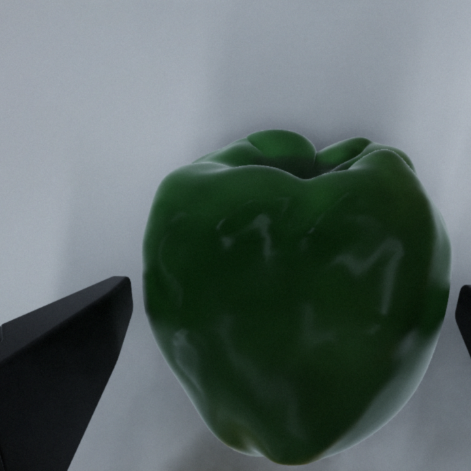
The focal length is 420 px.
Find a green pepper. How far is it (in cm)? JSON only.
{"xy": [332, 349], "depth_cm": 8.5}
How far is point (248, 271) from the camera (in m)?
0.081
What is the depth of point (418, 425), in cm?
15.8
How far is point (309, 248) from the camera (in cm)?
7.9
